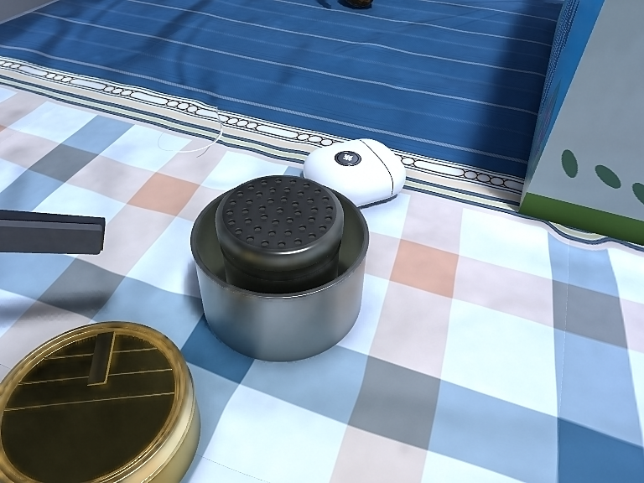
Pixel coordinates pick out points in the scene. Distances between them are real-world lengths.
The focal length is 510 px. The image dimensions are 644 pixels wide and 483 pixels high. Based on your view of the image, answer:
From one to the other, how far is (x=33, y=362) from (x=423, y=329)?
15.3cm

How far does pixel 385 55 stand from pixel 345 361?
1.025 feet

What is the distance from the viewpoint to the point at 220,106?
368mm

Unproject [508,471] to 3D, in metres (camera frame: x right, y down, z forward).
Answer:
(0.066, 0.081, 0.182)

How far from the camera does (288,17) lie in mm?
501

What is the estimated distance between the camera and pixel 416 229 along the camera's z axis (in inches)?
10.86

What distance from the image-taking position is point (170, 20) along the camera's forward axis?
19.10 inches

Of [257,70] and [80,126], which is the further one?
[257,70]

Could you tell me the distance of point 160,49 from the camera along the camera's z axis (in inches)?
17.16

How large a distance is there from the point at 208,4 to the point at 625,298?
0.462 m

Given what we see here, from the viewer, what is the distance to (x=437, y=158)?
32.6 cm

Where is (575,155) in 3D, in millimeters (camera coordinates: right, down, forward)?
(125, -42, 253)

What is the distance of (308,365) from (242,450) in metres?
0.043

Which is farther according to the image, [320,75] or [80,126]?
[320,75]

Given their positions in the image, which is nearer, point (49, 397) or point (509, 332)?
point (49, 397)

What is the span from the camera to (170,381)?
175 mm

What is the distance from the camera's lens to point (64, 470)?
15.3cm
